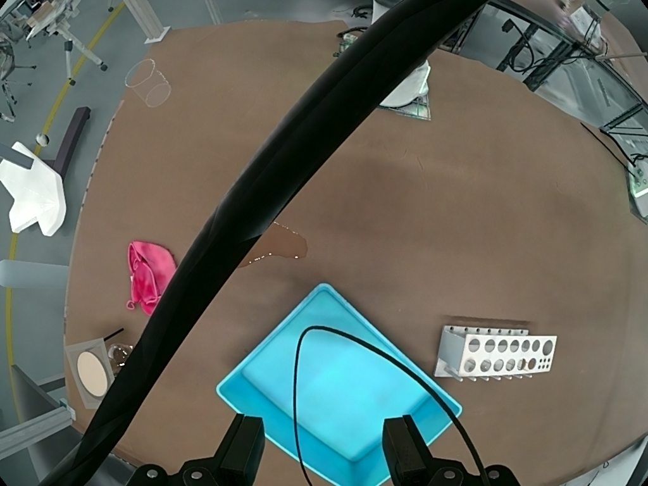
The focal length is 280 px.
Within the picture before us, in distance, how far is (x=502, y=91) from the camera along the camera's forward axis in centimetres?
53.5

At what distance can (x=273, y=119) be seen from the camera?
0.512 metres

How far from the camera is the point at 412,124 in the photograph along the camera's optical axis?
0.514 meters

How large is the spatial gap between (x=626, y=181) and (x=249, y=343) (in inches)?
48.96

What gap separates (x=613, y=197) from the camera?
0.506 m

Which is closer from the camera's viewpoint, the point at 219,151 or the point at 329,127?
the point at 329,127

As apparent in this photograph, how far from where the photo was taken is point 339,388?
44.5 cm

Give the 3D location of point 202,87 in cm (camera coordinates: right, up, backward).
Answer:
(-28.0, 36.0, -52.5)

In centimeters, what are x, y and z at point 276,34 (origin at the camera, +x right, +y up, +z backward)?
(-12.0, 52.4, -54.7)

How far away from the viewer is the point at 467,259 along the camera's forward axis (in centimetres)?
47.9

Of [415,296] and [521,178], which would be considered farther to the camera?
[521,178]

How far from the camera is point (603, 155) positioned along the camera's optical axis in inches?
20.62

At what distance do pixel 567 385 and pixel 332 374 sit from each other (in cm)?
62.2

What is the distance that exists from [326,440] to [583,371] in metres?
0.689

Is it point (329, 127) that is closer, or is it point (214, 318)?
point (329, 127)

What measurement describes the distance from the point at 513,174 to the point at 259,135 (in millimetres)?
557

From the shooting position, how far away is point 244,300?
46.7 cm
